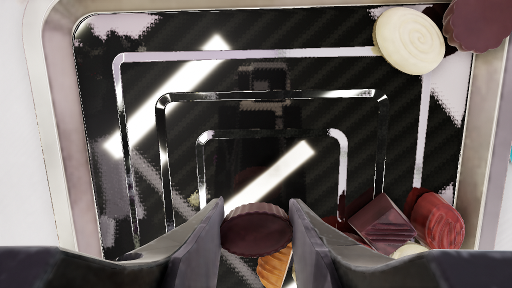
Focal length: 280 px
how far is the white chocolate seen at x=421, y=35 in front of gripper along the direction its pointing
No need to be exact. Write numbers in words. Five centimetres.
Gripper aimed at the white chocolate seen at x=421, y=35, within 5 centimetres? Nope.
